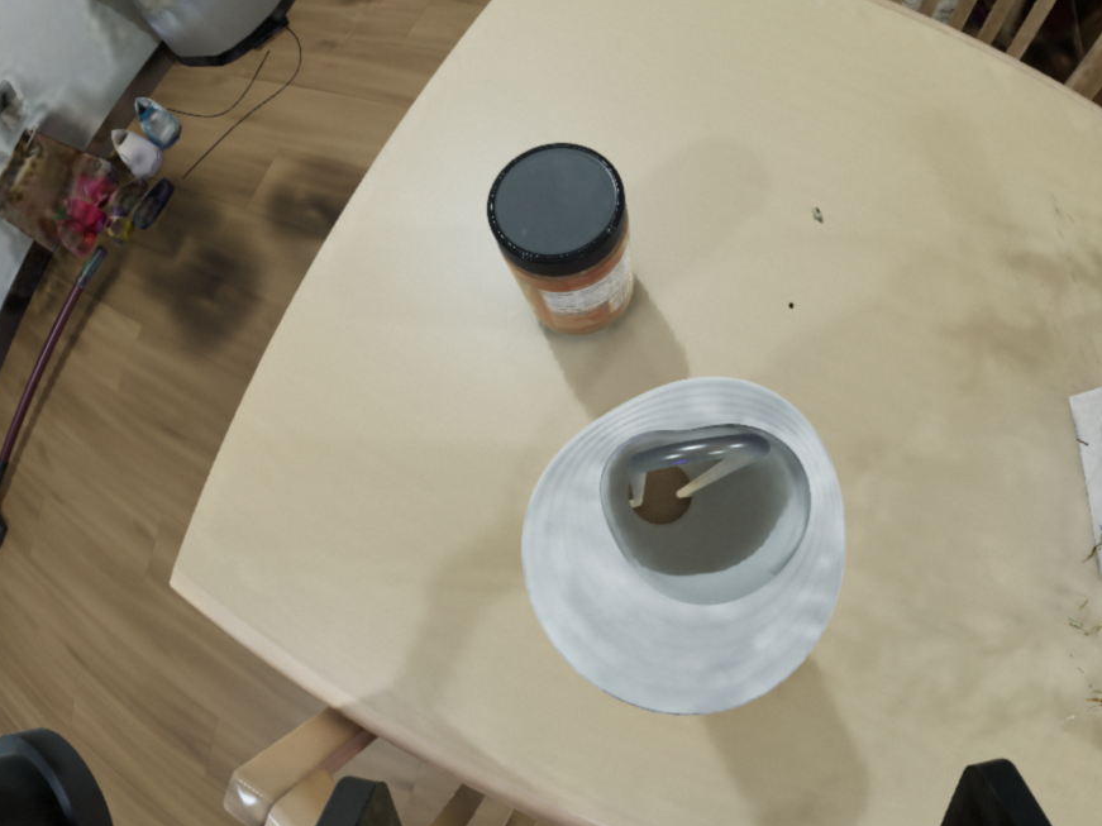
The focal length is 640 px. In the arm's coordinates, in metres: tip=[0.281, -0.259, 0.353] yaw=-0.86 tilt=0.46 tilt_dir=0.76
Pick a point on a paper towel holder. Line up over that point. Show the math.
Paper towel holder: pixel (742, 444)
Going straight down, the gripper lands at: (659, 591)
Gap right in the picture ≈ 0.015 m
Gap up in the picture ≈ 0.059 m
Picture right, in the arm's axes = (cos(yaw), sin(yaw)) = (cos(-0.86), sin(-0.86)) = (0.652, -0.758)
Picture up, in the arm's axes = (-sin(yaw), cos(yaw)) = (0.758, 0.652)
Move = gap right × picture right + gap up × picture up = 0.015 × (0.652, -0.758) + 0.059 × (0.758, 0.652) = (0.055, 0.027) m
New position = tip + move = (0.281, -0.259) + (0.055, 0.027) = (0.336, -0.232) m
Length of the move = √(0.055² + 0.027²) = 0.061 m
Lined up already (within 0.02 m)? 0.061 ≥ 0.02, so no
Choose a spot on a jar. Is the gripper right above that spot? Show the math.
Jar: pixel (554, 304)
Going straight down, the gripper lands at: (659, 591)
Gap right in the picture ≈ -0.062 m
Gap up in the picture ≈ 0.169 m
Picture right, in the arm's axes = (cos(yaw), sin(yaw)) = (cos(-0.86), sin(-0.86)) = (0.652, -0.758)
Picture up, in the arm's axes = (-sin(yaw), cos(yaw)) = (0.758, 0.652)
Move = gap right × picture right + gap up × picture up = -0.062 × (0.652, -0.758) + 0.169 × (0.758, 0.652) = (0.088, 0.157) m
New position = tip + move = (0.281, -0.259) + (0.088, 0.157) = (0.369, -0.102) m
Length of the move = √(0.088² + 0.157²) = 0.180 m
Lined up (within 0.02 m)? 0.180 ≥ 0.02, so no
